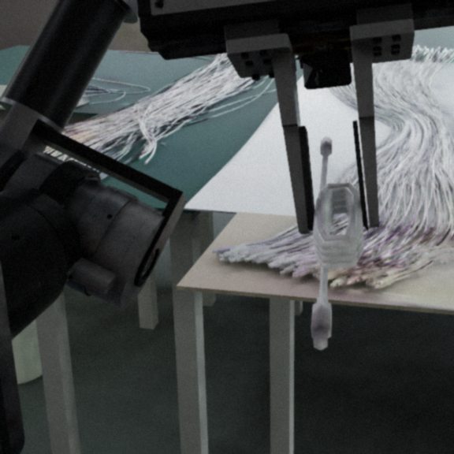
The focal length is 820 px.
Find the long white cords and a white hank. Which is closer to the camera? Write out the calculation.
Long white cords: at (433, 115), depth ≈ 171.0 cm
White hank: at (338, 247), depth ≈ 32.1 cm
Comparison: 32.1 < 171.0
Closer: white hank
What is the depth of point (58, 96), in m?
0.659
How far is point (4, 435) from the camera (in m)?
0.465
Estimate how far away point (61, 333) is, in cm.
153.2
